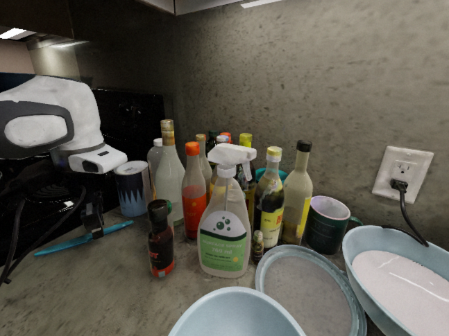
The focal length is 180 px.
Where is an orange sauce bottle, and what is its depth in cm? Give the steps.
Position in the image: (191, 204)
Endpoints: (181, 197), (205, 197)
Apparent size = 205 - 181 = 24 px
Actual size: about 5.4 cm
Depth = focal length * actual size / apparent size = 180 * 5.4 / 24 = 40.5 cm
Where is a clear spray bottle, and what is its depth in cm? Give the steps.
Position in the image: (230, 245)
Endpoints: (198, 225), (250, 228)
Apparent size = sqrt((250 - 198)^2 + (228 - 225)^2) = 52 px
Actual size: about 10.0 cm
Depth = focal length * actual size / apparent size = 180 * 10.0 / 52 = 34.6 cm
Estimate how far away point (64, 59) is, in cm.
108.3
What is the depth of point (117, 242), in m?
0.43
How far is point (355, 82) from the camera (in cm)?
38.0
